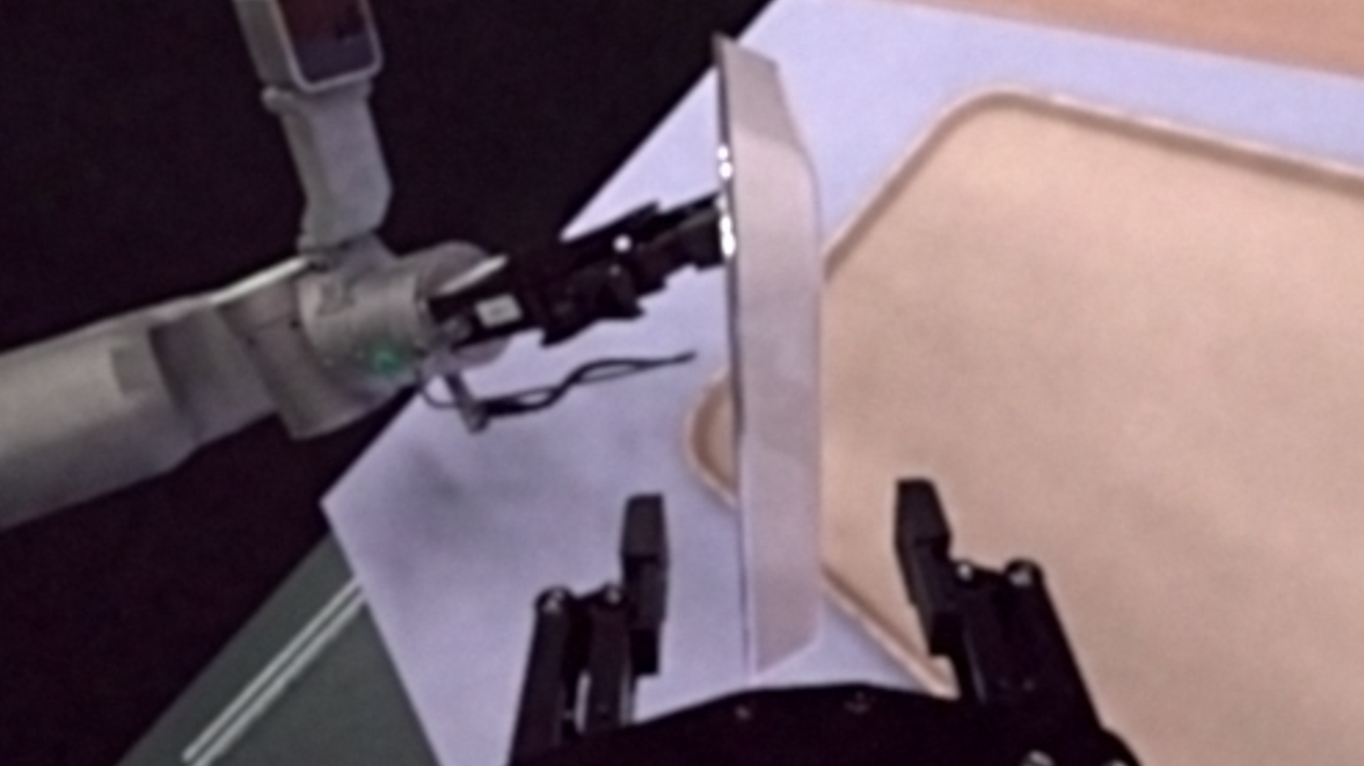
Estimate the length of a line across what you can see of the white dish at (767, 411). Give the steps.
Actual size ≈ 15.5 cm
Opposite edges: (763, 55), (793, 658)
Size in the image = √((793 - 763)² + (658 - 55)²) = 604 px
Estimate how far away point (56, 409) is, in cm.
37.9
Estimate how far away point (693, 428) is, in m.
0.44
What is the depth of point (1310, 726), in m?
0.26
